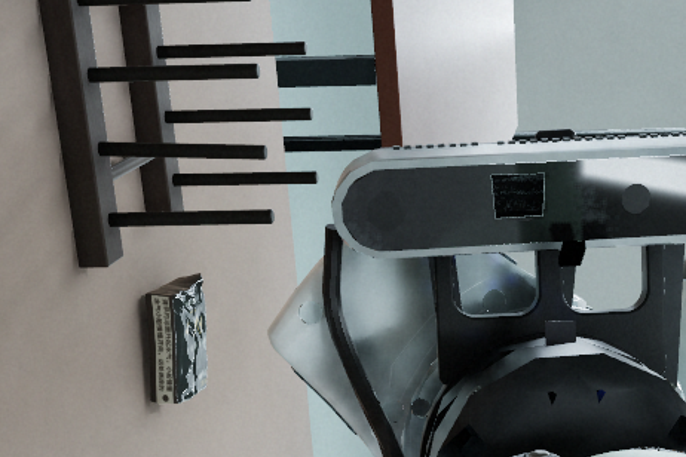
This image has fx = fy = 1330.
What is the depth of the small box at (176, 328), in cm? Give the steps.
True size ~ 8.3 cm
Edge pixels: (174, 279), (180, 403)
Size in the image = sqrt((180 - 174)**2 + (403 - 279)**2) = 124 px
Distance from the camera = focal length * true size / size in the image = 1330 * 8.3 / 124 = 89.0 cm
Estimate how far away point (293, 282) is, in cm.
119.0
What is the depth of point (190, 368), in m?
0.843
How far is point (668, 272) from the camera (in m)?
0.373
